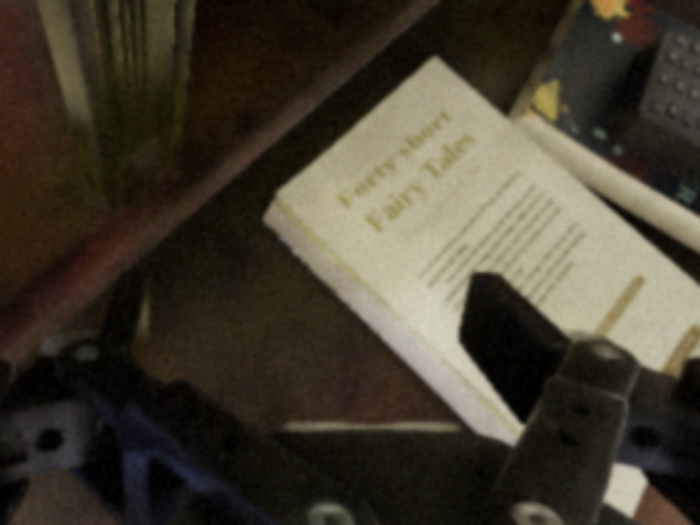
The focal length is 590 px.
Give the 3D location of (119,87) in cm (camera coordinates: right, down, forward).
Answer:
(-7.5, -5.6, 17.8)

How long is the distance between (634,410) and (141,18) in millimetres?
154

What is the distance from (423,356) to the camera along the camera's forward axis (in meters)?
0.283

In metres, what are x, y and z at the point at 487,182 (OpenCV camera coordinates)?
(0.062, -0.039, 0.314)

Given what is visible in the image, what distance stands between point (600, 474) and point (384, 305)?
19.1cm

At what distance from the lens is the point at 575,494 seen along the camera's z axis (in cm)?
8.4

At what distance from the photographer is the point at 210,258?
0.920 feet

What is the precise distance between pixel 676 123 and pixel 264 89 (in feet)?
0.635

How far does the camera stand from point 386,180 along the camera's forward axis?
11.65 inches

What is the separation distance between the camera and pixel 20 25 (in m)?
0.125

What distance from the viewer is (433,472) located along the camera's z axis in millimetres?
93

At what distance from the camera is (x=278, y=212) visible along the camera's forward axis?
0.913 feet

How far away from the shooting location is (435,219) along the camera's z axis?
0.976 feet

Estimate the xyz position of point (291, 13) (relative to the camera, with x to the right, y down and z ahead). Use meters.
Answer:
(-0.037, -0.137, 0.329)

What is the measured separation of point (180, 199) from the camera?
278mm
